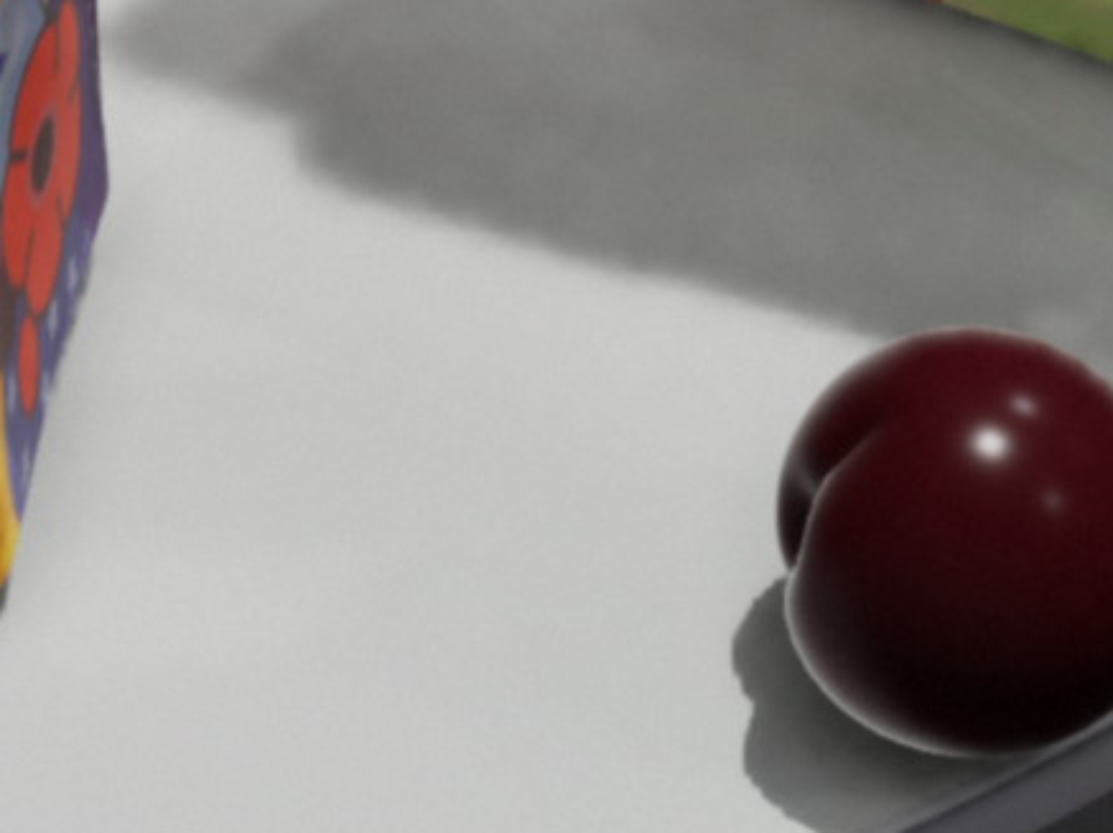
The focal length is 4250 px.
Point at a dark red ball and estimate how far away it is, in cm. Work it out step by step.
Pixel: (941, 554)
Opposite edges: (980, 326), (980, 755)
Size in pixels = 755 - 326 = 429 px
True size: about 5.3 cm
Distance from the camera = focal length * true size / size in pixels = 4250 * 5.3 / 429 = 52.5 cm
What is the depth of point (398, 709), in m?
0.537
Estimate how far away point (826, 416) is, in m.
0.521
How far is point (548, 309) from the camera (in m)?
0.590
